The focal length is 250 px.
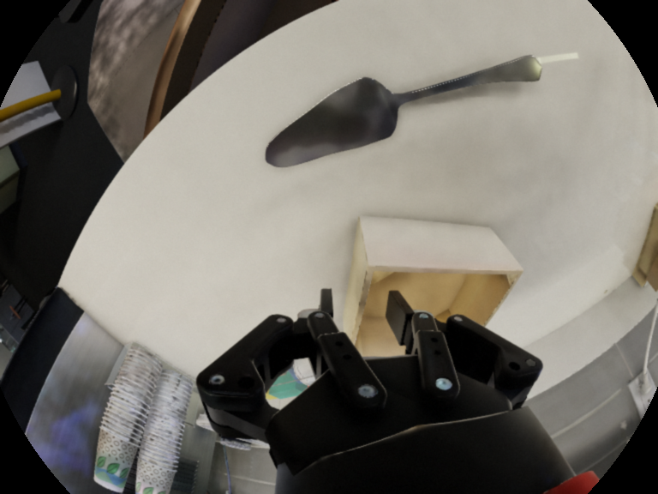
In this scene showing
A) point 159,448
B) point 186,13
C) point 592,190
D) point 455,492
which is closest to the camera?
point 455,492

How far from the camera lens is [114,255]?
229 millimetres

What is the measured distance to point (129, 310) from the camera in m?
0.30

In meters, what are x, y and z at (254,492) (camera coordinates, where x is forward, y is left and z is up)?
(0.374, 0.184, -0.611)

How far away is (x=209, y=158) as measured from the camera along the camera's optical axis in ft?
0.55

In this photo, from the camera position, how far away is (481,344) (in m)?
0.09

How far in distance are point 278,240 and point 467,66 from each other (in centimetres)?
20.9

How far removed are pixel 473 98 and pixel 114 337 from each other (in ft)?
2.30

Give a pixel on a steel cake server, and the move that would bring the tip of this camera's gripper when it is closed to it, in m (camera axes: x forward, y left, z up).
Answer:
(358, 126), offset (-0.012, 0.001, 0.119)

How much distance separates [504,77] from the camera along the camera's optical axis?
0.338 feet

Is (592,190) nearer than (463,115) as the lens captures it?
No

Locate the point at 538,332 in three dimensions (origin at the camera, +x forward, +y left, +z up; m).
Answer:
(0.337, -0.409, -0.166)

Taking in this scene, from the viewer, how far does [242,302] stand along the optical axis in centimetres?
26.7

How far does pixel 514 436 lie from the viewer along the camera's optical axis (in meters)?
0.03

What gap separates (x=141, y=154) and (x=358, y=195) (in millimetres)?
192

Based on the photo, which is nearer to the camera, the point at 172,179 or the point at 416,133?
the point at 416,133

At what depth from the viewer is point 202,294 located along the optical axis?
262mm

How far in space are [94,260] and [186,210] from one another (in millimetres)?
213
